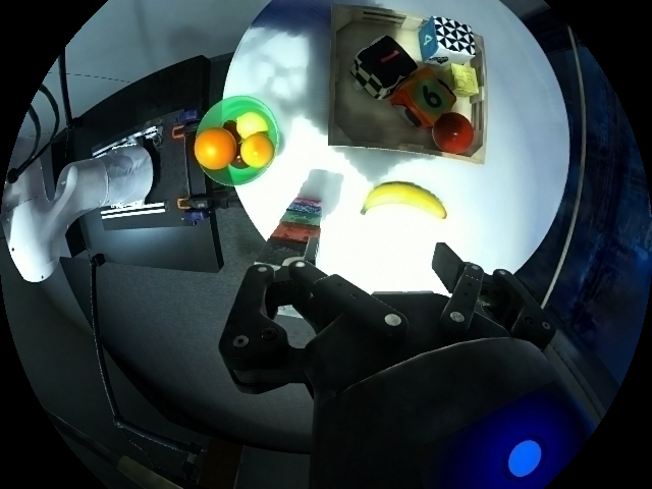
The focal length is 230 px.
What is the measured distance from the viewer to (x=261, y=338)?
66mm

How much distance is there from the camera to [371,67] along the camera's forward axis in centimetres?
26.0

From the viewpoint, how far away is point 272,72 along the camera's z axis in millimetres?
332

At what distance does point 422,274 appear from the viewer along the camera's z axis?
492 millimetres

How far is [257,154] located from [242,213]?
1.337m

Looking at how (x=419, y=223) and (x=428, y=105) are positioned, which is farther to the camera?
(x=419, y=223)

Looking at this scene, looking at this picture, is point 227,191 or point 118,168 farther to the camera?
point 227,191

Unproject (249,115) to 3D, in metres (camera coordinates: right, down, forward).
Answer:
(-0.129, -0.216, 0.320)

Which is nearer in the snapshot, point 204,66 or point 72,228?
point 204,66

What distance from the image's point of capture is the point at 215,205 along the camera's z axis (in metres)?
0.550

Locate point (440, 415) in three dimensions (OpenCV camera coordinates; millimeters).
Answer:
(18, 27, 25)

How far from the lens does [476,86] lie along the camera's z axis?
274 millimetres

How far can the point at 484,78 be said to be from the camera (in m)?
0.268

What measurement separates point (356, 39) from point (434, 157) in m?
0.280

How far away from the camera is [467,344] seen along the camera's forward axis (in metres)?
0.037

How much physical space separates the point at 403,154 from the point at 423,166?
47 millimetres

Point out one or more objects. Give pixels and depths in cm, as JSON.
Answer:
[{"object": "banana", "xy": [412, 195], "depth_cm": 38.2}, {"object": "patterned cube", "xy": [446, 46], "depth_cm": 23.1}, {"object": "orange cube", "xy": [410, 98], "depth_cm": 28.3}, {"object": "orange fruit", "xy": [211, 153], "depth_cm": 29.0}]

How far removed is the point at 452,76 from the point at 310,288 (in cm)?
43.4
